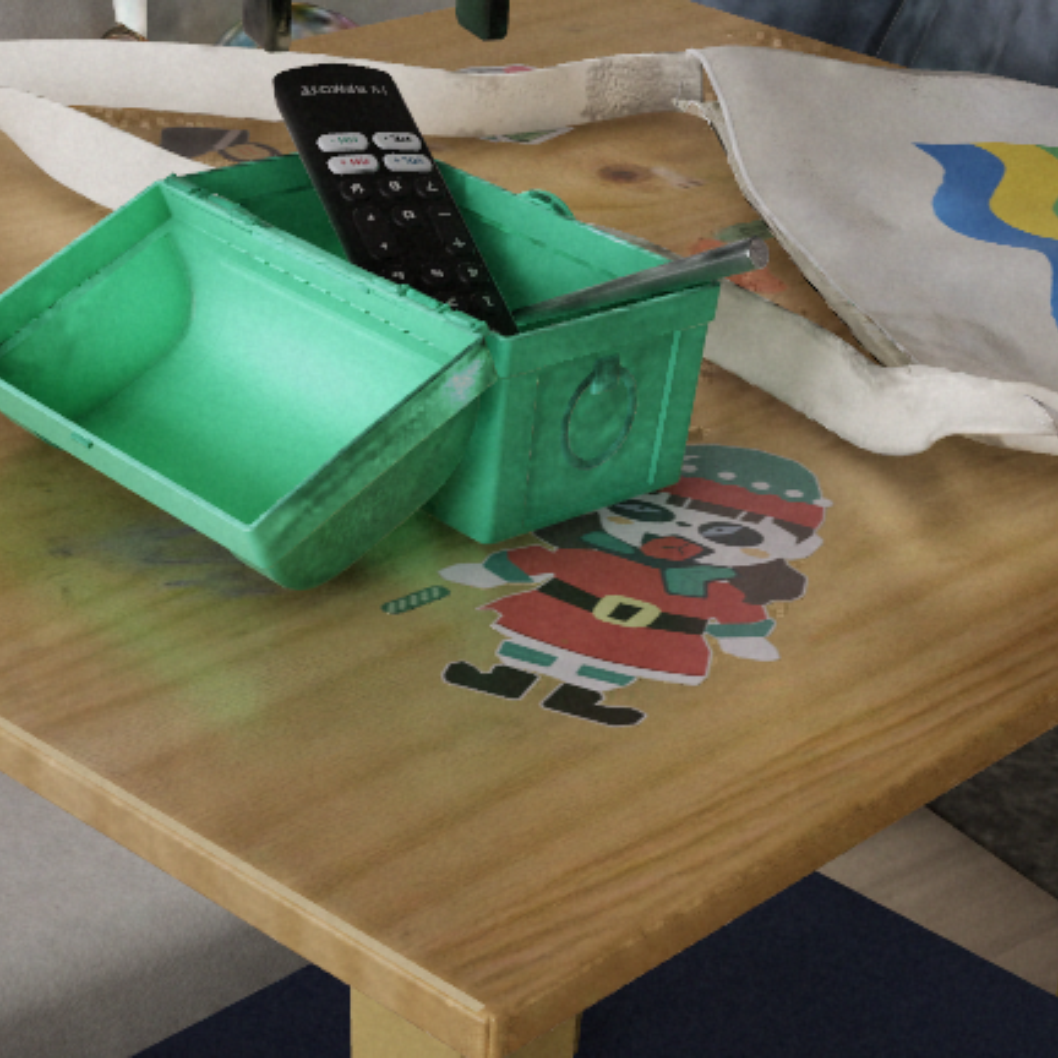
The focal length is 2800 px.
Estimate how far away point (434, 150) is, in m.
0.989
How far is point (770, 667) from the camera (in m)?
0.663
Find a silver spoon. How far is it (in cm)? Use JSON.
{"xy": [596, 297], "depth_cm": 74.1}
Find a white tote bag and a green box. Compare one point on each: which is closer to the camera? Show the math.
White tote bag: at (985, 187), depth ≈ 98.6 cm
Green box: at (351, 424), depth ≈ 71.9 cm
Depths: 71.9 < 98.6
Answer: green box
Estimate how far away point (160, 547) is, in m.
0.692
